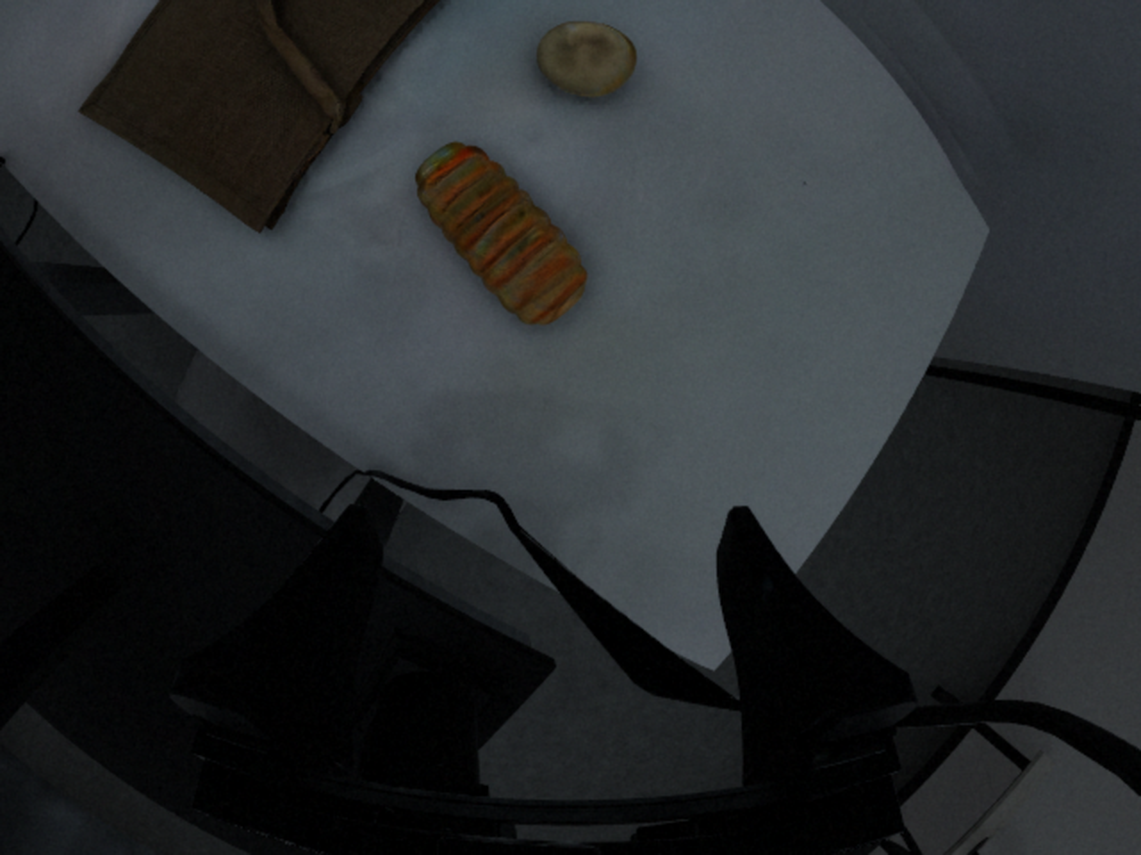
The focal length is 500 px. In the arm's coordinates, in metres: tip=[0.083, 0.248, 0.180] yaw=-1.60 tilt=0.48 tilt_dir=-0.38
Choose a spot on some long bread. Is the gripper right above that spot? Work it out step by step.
Long bread: at (448, 179)
Where the gripper would land: (503, 400)
Gap right in the image ≈ -0.039 m
Gap up in the image ≈ 0.159 m
Image right, in the arm's axes = (cos(yaw), sin(yaw)) = (cos(-1.60), sin(-1.60)) = (-0.029, -1.000)
Image up, in the arm's axes = (-sin(yaw), cos(yaw)) = (1.000, -0.029)
Move = gap right × image right + gap up × image up = -0.039 × (-0.029, -1.000) + 0.159 × (1.000, -0.029) = (0.160, 0.034) m
New position = tip + move = (0.083, 0.248) + (0.160, 0.034) = (0.243, 0.282) m
Length of the move = √(0.160² + 0.034²) = 0.164 m
Lined up (within 0.02 m)? 0.164 ≥ 0.02, so no
